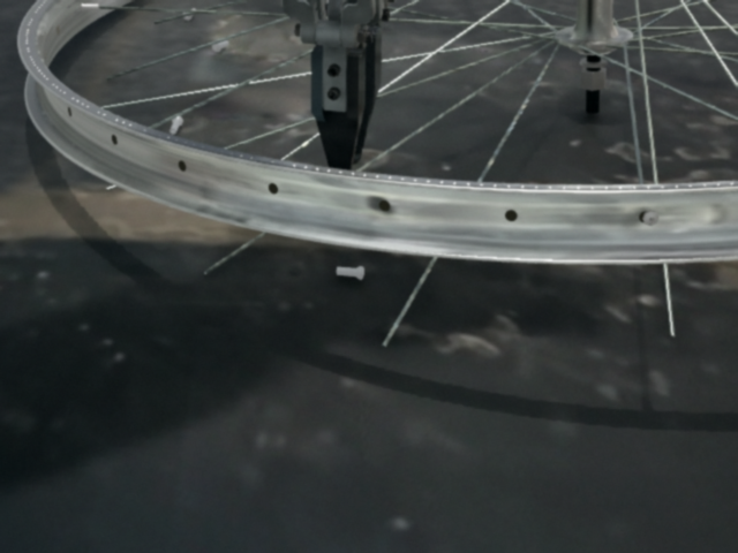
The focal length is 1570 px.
[INFO] sensor-to-silver spoked bicycle wheel at pixel <162, 158> distance (centimeters): 66
[INFO] the surface at <442, 237> distance to camera (centimeters): 60
[INFO] range to the surface at <80, 156> (centimeters): 71
[INFO] viewer distance to the surface at <106, 6> (centimeters): 90
[INFO] camera depth of the surface at <510, 209> (centimeters): 59
[INFO] the surface at <616, 23> vs the surface at <408, 214> farther: surface at <616, 23>
[INFO] the surface at <465, 245> z distance from camera (centimeters): 60
